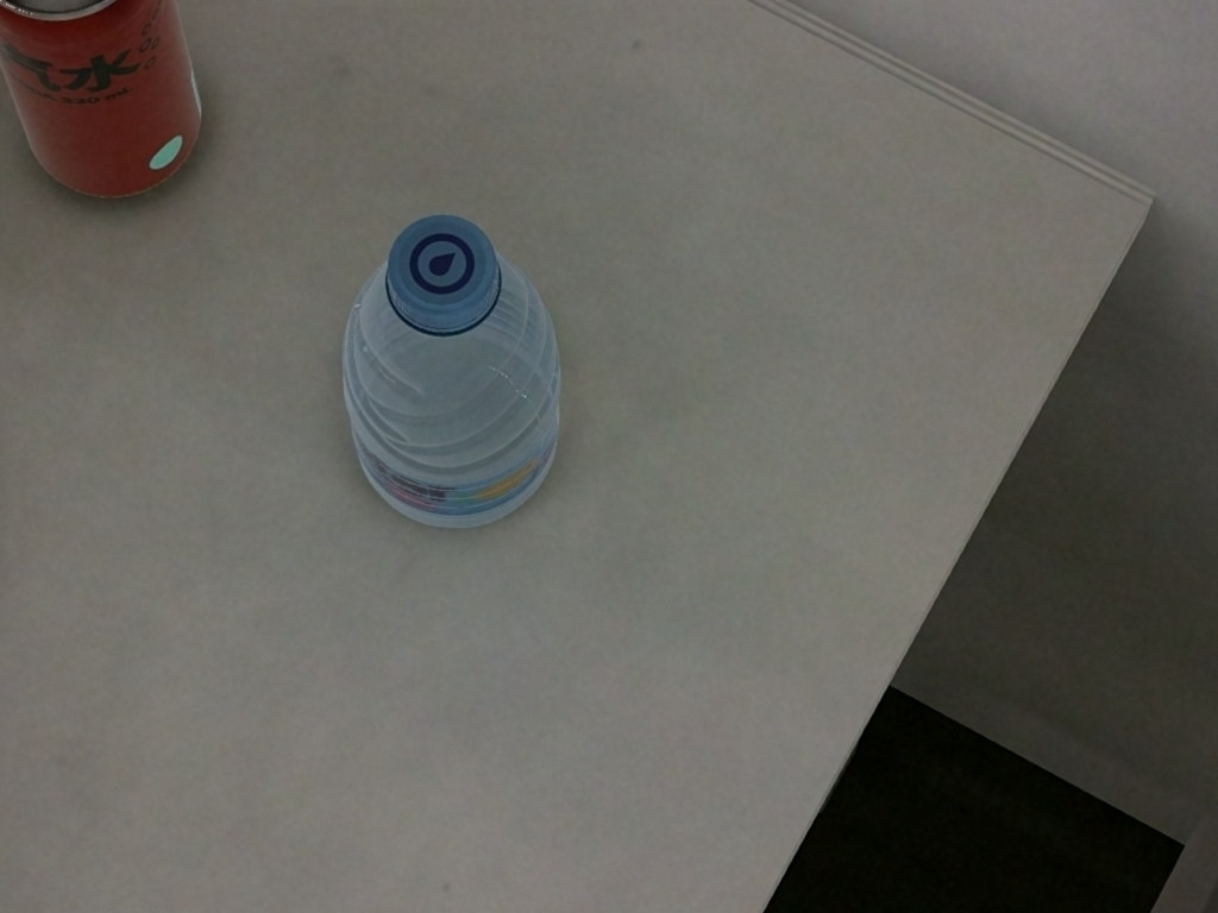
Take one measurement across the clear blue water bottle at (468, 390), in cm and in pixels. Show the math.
True size ~ 6.5 cm
Opposite edges: (345, 401), (559, 382)
Size in the image = sqrt((559 - 345)**2 + (401 - 382)**2) = 215 px
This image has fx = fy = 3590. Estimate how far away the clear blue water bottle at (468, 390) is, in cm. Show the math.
Distance = focal length * true size / size in the image = 3590 * 6.5 / 215 = 108.5 cm
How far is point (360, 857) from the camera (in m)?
1.115
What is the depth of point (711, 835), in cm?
111.9
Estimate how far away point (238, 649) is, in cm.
113.4
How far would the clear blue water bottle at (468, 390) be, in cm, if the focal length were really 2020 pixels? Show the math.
Distance = focal length * true size / size in the image = 2020 * 6.5 / 215 = 61.1 cm
